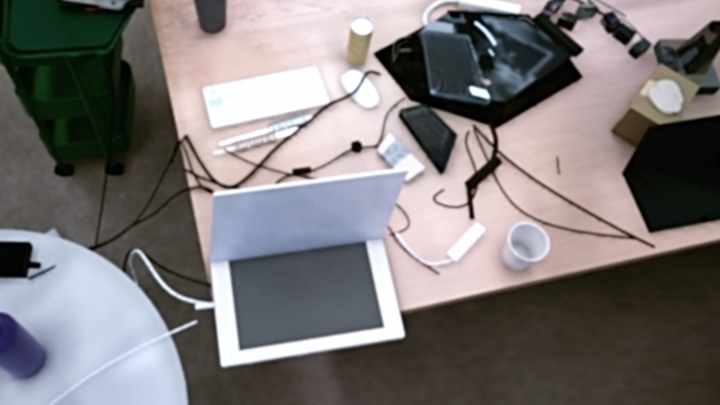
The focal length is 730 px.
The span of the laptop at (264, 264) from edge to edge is 0.4 m.
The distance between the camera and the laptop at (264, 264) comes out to 1.5 m.
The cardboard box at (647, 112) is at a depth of 1.6 m.
